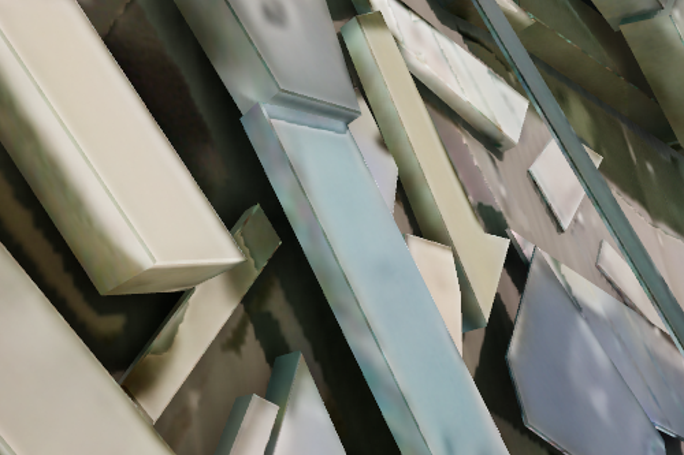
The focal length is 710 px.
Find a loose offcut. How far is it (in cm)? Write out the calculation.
Position in the image: (422, 163)
Endpoints: (374, 10), (492, 302)
Apparent size = √((492 - 374)² + (302 - 10)²) = 315 px
Actual size ≈ 10.7 cm
Distance from the camera = focal length × actual size / apparent size = 710 × 10.7 / 315 = 24.1 cm
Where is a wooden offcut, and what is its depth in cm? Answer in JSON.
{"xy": [138, 242], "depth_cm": 14.2}
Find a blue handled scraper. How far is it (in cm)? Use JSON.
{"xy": [590, 417], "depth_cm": 22.5}
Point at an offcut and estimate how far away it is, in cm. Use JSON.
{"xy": [484, 114], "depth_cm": 27.5}
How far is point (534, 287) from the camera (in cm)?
23.7
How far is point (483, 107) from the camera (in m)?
0.28
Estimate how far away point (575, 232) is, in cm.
30.0
